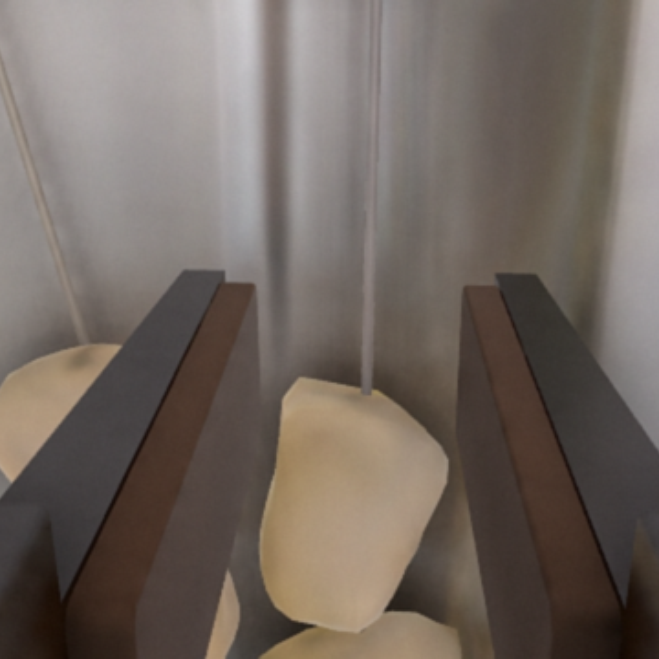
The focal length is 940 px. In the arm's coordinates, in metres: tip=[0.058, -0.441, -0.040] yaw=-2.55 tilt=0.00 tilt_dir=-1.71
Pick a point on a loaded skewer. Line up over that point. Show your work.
Loaded skewer: at (335, 517)
Where the gripper would land: (364, 210)
Error right in the image ≈ -0.003 m
Error up in the image ≈ -0.041 m
Image right, in the arm's axes = (cos(yaw), sin(yaw)) = (cos(-2.55), sin(-2.55)) = (-0.830, -0.558)
Image up, in the arm's axes = (-sin(yaw), cos(yaw)) = (0.558, -0.830)
Move = error right × image right + error up × image up = -0.003 × (-0.830, -0.558) + (-0.041) × (0.558, -0.830) = (-0.020, 0.036) m
Target = tip + move = (0.058, -0.441) + (-0.020, 0.036) = (0.038, -0.405) m
Length of the move = √((-0.020)² + 0.036²) = 0.041 m
Already lined up (within 0.02 m)? 0.041 ≥ 0.02, so no
